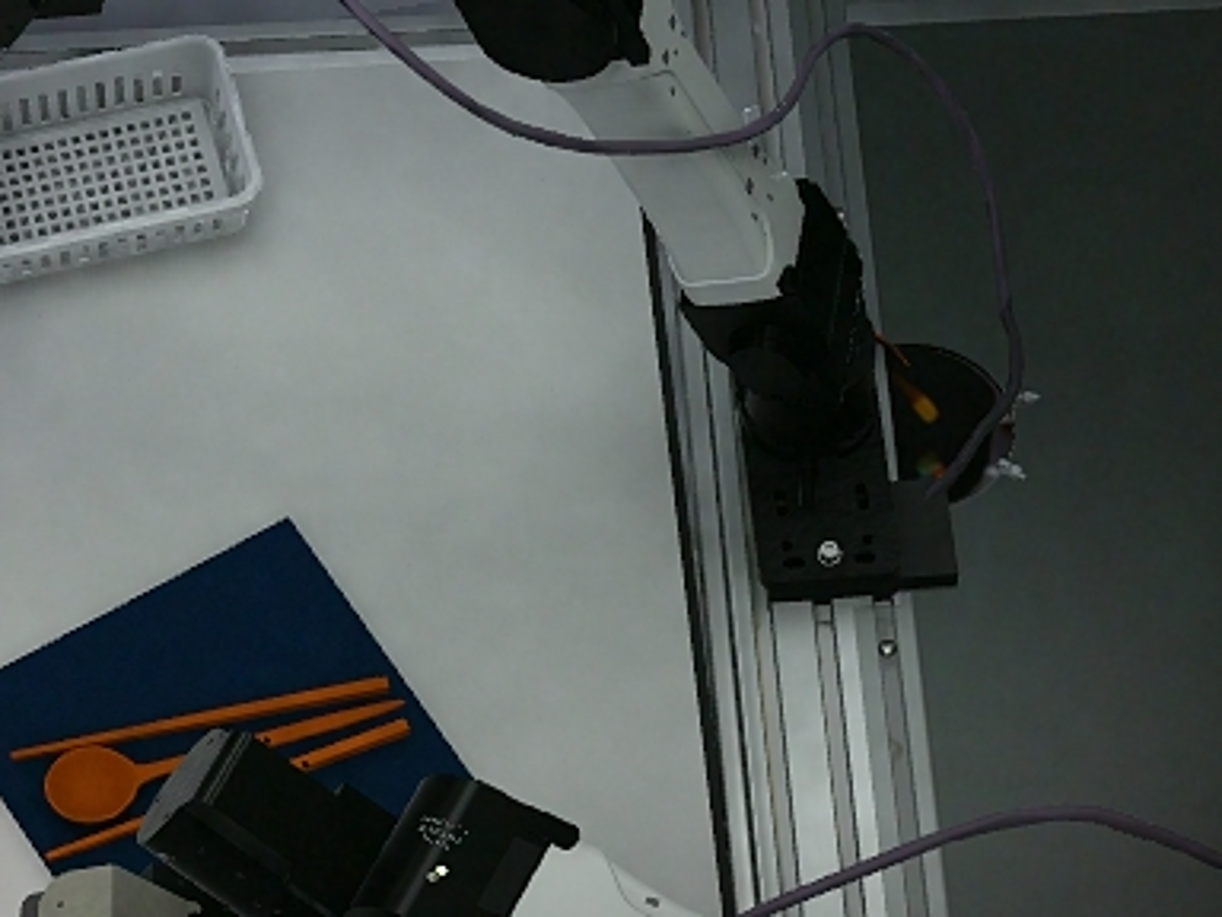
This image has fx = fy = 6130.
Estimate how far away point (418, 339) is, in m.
3.107
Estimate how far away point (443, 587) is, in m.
3.029
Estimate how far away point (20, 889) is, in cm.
294.2
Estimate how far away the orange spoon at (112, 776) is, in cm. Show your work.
Real size ≈ 3.4 cm
Opposite edges: (108, 818), (116, 751)
Apparent size = √((116 - 108)² + (818 - 751)²) = 67 px
Distance from the camera = focal length × real size / apparent size = 6130 × 3.4 / 67 = 311.1 cm
